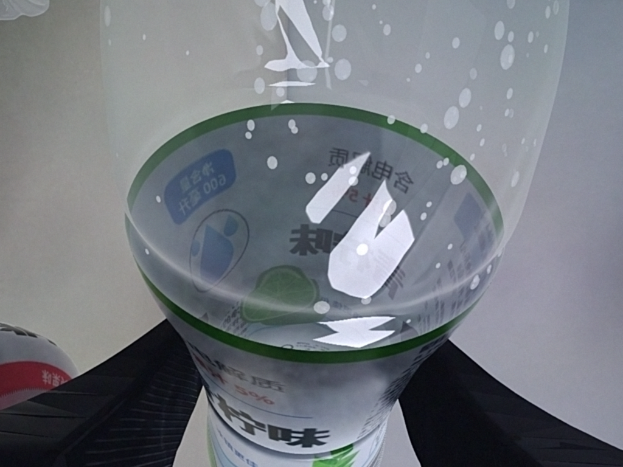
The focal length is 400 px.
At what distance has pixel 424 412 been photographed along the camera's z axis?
0.098 m

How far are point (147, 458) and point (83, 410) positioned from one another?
0.022 m

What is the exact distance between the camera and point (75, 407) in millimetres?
67

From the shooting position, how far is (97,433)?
6.2 centimetres

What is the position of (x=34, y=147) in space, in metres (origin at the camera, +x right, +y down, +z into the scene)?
(-0.197, -0.061, 0.283)

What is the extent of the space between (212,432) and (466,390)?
3.28 inches

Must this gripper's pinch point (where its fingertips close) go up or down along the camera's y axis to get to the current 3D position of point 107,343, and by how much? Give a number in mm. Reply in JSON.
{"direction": "down", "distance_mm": 62}

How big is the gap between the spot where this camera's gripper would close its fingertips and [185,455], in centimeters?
37.0

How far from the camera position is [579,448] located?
6.1cm

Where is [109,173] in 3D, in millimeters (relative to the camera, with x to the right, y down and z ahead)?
(-167, -49, 329)

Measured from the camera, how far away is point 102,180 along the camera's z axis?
0.324 metres

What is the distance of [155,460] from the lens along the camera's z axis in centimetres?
8.4

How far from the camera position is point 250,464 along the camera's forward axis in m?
0.108

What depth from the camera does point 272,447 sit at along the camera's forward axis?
93mm

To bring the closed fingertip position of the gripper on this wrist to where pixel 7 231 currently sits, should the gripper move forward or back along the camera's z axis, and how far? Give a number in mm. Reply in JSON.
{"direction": "forward", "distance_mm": 150}

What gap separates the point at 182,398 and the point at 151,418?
0.019 metres

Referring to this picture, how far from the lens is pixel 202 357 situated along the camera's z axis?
68 millimetres

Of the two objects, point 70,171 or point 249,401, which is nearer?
point 249,401

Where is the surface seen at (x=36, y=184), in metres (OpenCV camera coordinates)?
(-0.197, -0.035, 0.286)

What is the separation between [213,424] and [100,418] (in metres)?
0.060

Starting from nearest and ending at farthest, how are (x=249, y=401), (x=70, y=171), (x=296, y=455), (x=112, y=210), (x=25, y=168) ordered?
(x=249, y=401) < (x=296, y=455) < (x=25, y=168) < (x=70, y=171) < (x=112, y=210)

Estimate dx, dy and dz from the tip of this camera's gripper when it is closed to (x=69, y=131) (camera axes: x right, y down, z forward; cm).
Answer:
(-18.1, -10.8, 17.9)

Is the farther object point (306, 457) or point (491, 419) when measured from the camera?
point (306, 457)

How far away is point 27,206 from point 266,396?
29.1 centimetres

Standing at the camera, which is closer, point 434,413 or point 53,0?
point 434,413

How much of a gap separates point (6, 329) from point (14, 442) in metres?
0.119

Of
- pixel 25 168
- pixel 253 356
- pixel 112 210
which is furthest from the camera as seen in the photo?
pixel 112 210
